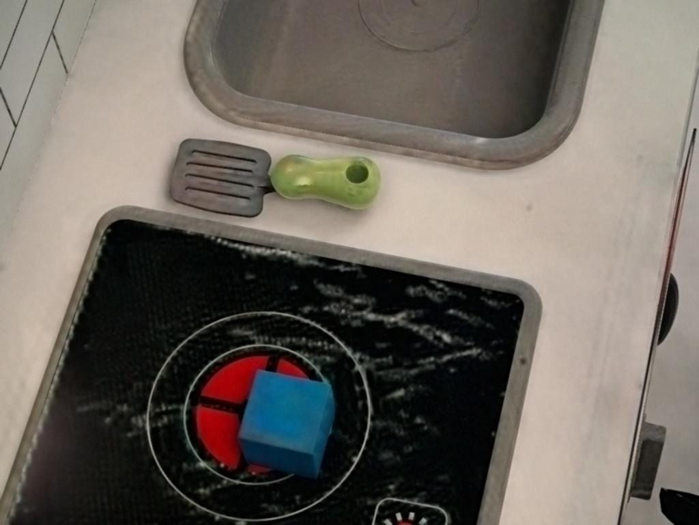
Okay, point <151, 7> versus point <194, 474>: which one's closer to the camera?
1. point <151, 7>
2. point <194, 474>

2

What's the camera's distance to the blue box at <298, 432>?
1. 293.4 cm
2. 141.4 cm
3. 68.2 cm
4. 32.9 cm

3

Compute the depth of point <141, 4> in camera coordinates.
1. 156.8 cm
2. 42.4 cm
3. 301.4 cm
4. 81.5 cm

4

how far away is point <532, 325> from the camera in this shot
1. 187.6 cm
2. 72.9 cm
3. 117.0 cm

2

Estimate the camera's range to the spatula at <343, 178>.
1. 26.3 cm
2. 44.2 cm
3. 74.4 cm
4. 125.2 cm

3

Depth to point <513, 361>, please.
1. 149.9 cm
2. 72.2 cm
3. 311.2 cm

2

